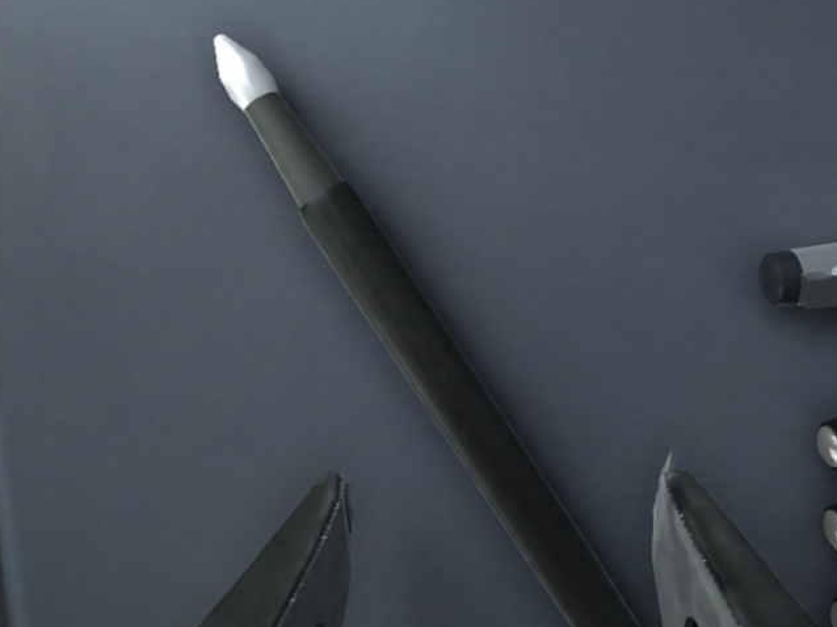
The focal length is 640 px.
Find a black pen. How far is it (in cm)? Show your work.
Pixel: (604, 609)
Edge pixels: (393, 359), (444, 326)
Size in pixels = √((444 - 393)² + (359 - 326)²) = 61 px
Physical size ≈ 1.0 cm
Distance = focal length × physical size / size in pixels = 640 × 1.0 / 61 = 10.5 cm
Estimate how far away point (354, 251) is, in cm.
10.6
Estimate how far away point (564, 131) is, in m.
0.116
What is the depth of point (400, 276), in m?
0.108
